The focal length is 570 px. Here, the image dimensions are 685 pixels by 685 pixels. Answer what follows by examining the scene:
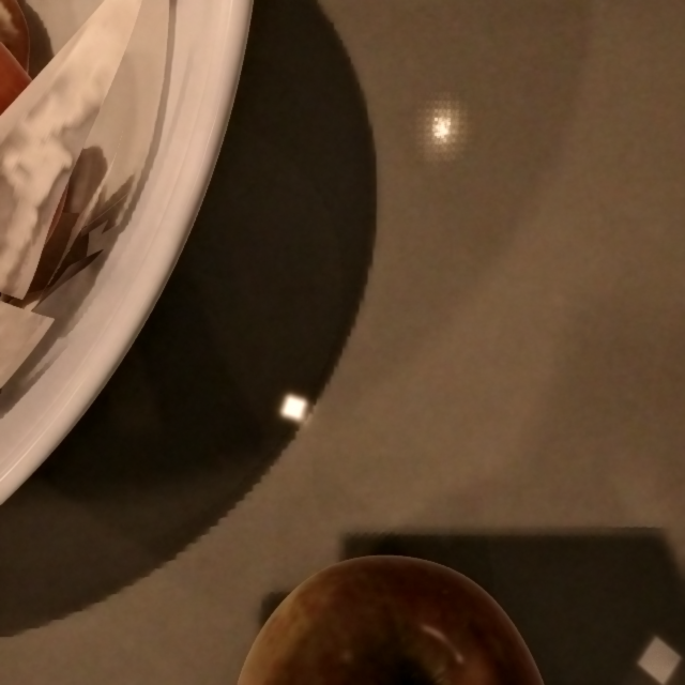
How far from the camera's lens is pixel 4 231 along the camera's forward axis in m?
0.108

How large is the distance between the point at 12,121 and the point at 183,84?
39mm

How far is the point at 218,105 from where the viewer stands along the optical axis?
4.09 inches

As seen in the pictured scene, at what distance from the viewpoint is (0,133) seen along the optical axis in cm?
9.8

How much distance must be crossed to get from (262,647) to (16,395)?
83 mm

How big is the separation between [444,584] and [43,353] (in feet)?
0.370

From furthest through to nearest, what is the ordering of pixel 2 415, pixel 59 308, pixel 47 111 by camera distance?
pixel 59 308, pixel 2 415, pixel 47 111

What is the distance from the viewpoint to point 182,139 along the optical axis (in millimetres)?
113

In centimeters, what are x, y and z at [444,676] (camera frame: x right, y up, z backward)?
(2.2, -7.2, -12.3)

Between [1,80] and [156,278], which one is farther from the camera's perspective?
[1,80]

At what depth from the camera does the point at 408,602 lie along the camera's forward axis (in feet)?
0.425

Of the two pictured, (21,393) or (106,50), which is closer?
(106,50)

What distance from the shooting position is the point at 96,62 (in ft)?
0.341

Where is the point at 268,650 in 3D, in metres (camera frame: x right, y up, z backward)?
(-0.017, -0.071, -0.132)

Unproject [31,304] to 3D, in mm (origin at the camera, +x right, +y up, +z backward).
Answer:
(-82, 10, -152)

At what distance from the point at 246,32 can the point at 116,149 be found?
80 mm

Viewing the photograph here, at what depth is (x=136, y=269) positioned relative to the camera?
11.0 centimetres

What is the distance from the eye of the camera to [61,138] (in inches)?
4.15

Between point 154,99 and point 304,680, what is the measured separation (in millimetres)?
137

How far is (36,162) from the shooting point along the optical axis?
10.4 centimetres

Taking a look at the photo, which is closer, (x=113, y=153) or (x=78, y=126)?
(x=78, y=126)

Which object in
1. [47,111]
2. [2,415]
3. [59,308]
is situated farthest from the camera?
[59,308]

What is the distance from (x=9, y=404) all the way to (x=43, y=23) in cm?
14.7
